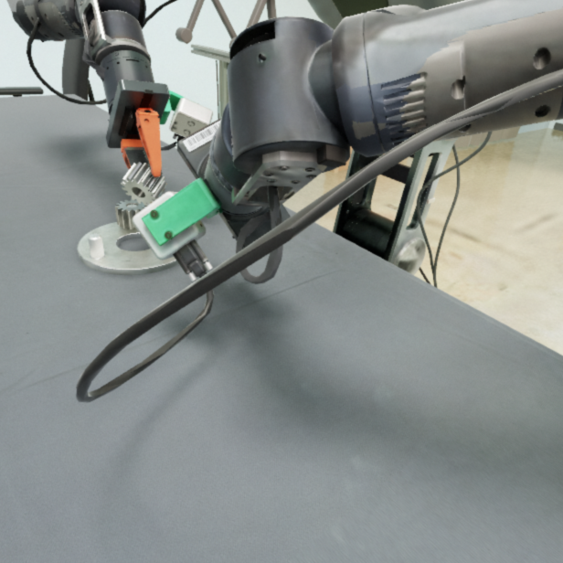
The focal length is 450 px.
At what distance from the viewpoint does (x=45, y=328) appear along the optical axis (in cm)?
41.5

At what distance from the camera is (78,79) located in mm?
1776

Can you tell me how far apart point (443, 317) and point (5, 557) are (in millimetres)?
409

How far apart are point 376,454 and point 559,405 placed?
174 mm

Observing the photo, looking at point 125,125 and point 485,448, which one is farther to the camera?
point 125,125

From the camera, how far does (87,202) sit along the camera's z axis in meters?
0.672

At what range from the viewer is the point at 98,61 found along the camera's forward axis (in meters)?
0.515

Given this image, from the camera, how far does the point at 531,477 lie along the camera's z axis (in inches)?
12.27

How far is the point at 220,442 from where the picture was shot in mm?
320

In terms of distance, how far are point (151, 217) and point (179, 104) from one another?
238 millimetres

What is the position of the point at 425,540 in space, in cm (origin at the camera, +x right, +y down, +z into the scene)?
(8.6, 15.5, 26.9)

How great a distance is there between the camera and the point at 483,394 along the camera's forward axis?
379mm

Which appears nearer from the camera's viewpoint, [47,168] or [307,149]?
[307,149]

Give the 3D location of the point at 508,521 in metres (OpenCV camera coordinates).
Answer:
(0.143, 0.151, 0.283)

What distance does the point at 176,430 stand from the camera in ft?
1.073

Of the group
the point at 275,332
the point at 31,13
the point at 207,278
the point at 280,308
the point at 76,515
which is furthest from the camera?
the point at 31,13

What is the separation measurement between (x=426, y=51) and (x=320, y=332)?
0.964 ft

